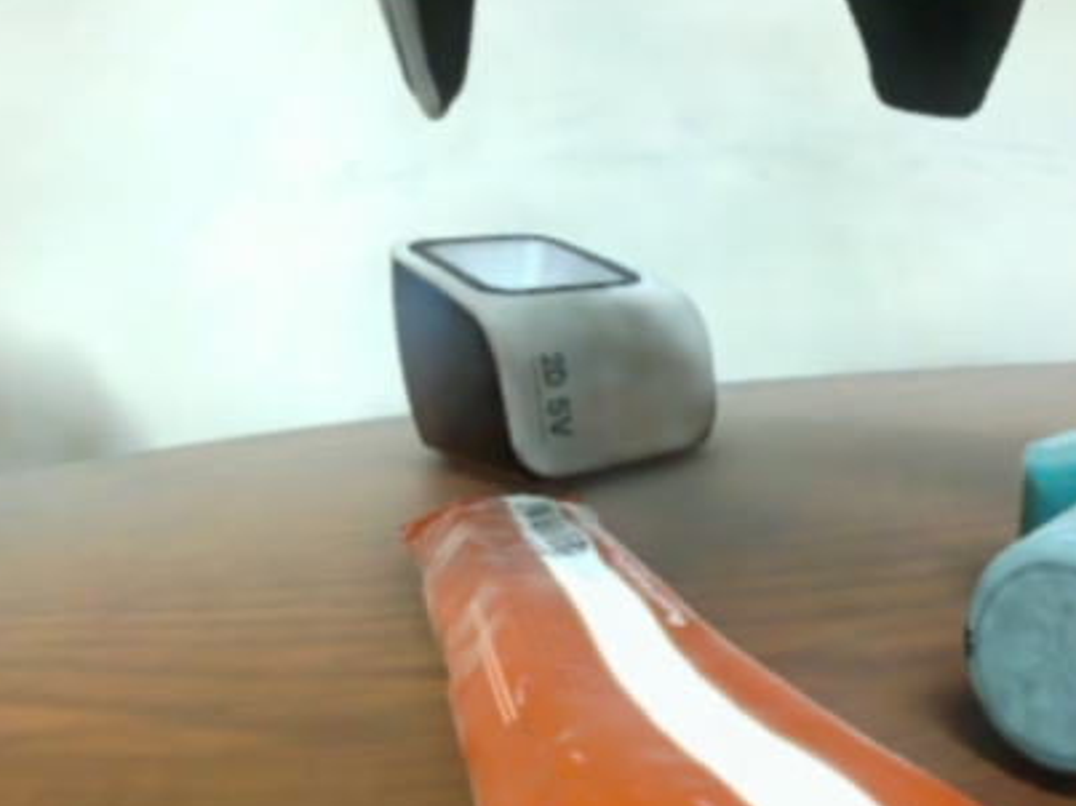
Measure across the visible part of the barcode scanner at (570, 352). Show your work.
True span ≈ 12.0 cm
Edges: (400, 365), (709, 343)
Span in the image = √((709 − 400)² + (365 − 343)²) = 310 px
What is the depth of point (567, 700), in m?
0.077
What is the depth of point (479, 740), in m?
0.076
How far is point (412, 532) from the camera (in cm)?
17.7
